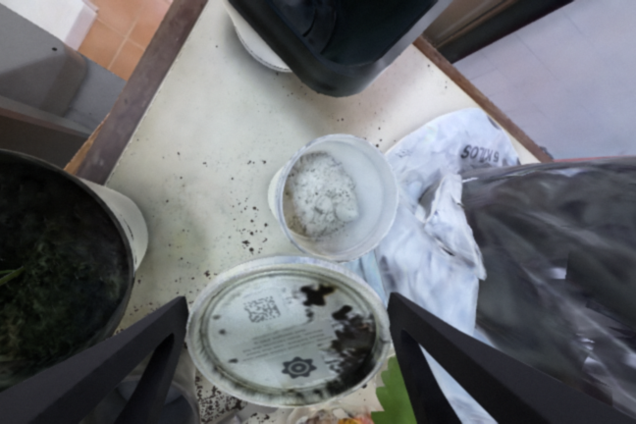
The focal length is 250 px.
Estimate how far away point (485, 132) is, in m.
0.275
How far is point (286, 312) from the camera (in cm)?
11.3
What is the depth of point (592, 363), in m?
0.121
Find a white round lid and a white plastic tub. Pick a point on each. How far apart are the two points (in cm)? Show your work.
White round lid: pixel (296, 325), depth ≈ 11.6 cm
White plastic tub: pixel (333, 199), depth ≈ 23.6 cm
Difference in the image plane ≈ 7.2 cm
Depth difference = 23.6 - 11.6 = 12.0 cm
Total distance = sqrt(difference in the image plane^2 + depth difference^2) = sqrt(7.2^2 + 12.0^2) = 14.0 cm
